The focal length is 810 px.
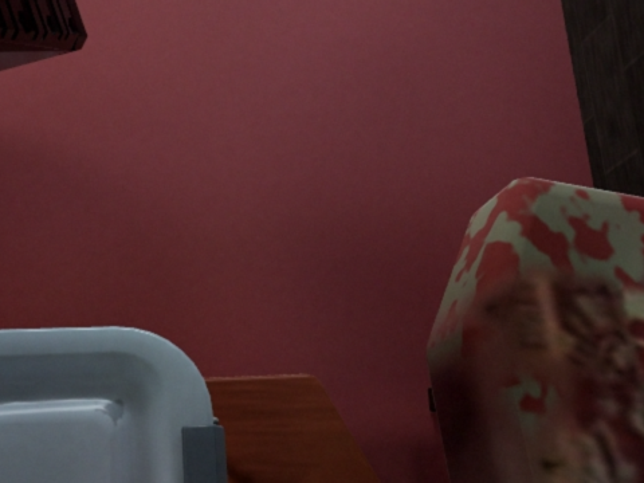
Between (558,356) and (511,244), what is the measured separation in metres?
0.114

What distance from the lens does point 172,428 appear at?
32.5 cm

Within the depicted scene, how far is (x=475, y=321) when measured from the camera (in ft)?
2.431

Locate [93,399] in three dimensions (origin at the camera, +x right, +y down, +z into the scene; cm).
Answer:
(-9.0, 6.2, 32.6)

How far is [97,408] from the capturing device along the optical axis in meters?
0.322

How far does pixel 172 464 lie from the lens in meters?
0.321

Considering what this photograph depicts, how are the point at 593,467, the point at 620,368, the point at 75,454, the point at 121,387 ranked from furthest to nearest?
1. the point at 620,368
2. the point at 593,467
3. the point at 121,387
4. the point at 75,454

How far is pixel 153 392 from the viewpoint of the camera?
33.2cm

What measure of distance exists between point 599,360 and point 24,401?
1.901ft

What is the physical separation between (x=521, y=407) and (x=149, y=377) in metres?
0.462

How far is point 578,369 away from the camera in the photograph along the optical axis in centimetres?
74.5

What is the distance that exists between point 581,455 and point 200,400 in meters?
0.489

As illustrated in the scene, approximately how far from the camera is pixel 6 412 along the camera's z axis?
312 millimetres

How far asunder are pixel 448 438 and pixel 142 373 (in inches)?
19.97

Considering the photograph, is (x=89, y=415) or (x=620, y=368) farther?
(x=620, y=368)

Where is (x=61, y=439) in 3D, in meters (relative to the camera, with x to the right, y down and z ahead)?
(-0.099, 0.075, 0.313)

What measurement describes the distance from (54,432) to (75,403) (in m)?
0.014

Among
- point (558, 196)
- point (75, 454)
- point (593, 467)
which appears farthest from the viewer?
point (558, 196)

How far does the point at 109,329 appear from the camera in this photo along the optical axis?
1.090 feet

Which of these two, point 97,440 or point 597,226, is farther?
point 597,226

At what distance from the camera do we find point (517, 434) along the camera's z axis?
70.2 cm

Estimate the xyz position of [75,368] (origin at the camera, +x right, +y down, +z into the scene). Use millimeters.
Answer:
(-98, 50, 327)

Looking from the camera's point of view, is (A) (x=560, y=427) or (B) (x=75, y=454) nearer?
(B) (x=75, y=454)
